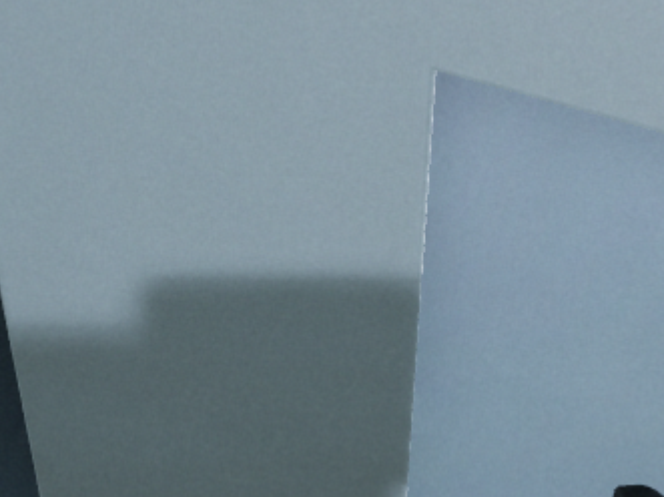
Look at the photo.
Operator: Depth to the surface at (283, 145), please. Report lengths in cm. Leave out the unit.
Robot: 8.9
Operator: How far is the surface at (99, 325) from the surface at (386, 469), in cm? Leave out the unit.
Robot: 2.9
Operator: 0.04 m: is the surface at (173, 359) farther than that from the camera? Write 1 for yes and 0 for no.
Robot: 1
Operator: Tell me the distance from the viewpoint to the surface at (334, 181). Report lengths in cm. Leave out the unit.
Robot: 9.1
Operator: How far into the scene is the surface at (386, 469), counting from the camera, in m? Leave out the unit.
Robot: 0.111
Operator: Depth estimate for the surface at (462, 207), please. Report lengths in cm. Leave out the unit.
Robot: 13.0
